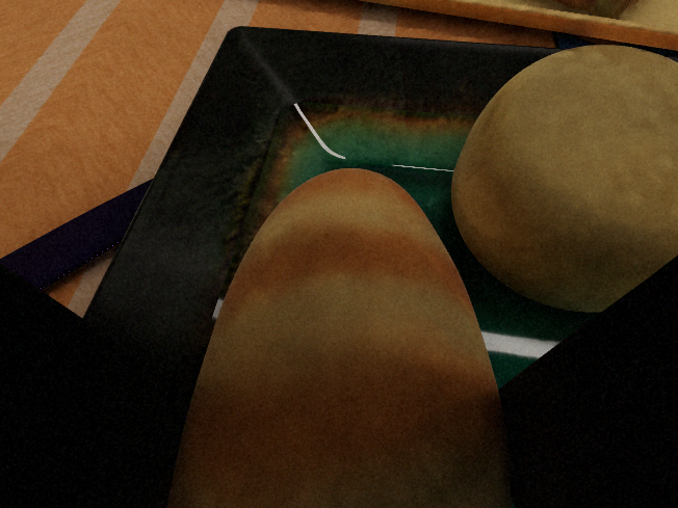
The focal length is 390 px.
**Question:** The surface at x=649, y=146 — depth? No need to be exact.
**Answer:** 3 in.

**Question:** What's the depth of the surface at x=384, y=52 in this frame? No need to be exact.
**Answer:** 5 in.

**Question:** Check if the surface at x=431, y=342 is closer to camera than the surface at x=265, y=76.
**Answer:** Yes.

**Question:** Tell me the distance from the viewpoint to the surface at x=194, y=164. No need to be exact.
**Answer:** 4 in.

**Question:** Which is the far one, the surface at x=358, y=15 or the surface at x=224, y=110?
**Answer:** The surface at x=358, y=15.

